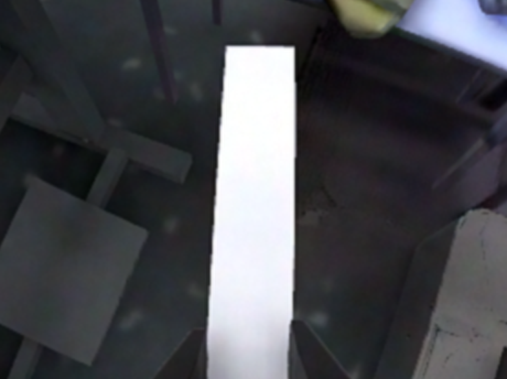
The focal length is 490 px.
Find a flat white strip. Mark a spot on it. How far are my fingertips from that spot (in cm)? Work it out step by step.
Where the fingertips would meet: pixel (247, 343), depth ≈ 11.0 cm
Flat white strip: pixel (233, 376), depth ≈ 10.9 cm
Ahead = object depth − fingertip depth = 10.9 − 11.0 = -0.1 cm
Right of the fingertips ≈ -0.3 cm
Down from the fingertips ≈ 0.8 cm
Straight-line distance = √(ahead² + right² + down²) = √((-0.1)² + (-0.3)² + 0.8²) = 0.9 cm
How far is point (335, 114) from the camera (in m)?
0.989
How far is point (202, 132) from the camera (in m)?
0.971
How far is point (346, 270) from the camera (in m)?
0.888
